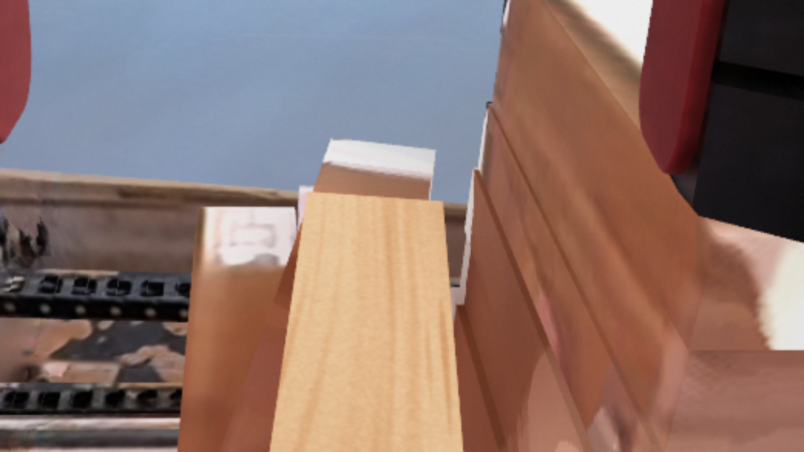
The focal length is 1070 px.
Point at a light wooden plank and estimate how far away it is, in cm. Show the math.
Position in the image: (392, 389)
Edge pixels: (284, 355), (454, 355)
Size in the image = 454 - 284 = 170 px
True size ≈ 4.2 cm
Distance from the camera = focal length · true size / size in the image = 1070 · 4.2 / 170 = 26.4 cm
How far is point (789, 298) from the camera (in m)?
0.219
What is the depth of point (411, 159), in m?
0.417
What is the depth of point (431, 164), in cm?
41.5
